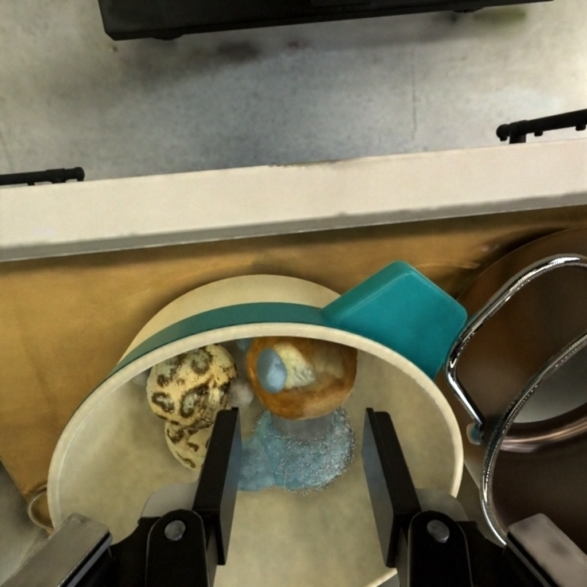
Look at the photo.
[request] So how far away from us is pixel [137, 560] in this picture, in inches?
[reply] It's about 3.4 inches away.
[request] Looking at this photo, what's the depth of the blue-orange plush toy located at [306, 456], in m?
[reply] Roughly 0.144 meters.
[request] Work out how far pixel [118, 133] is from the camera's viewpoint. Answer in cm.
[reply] About 58.2 centimeters from the camera.
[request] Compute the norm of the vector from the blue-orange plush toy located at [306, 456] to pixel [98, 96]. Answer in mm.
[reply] About 616 millimeters, straight-line.
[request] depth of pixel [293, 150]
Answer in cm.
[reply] The depth is 61.0 centimeters.
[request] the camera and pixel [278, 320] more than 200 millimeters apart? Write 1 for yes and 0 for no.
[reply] 0
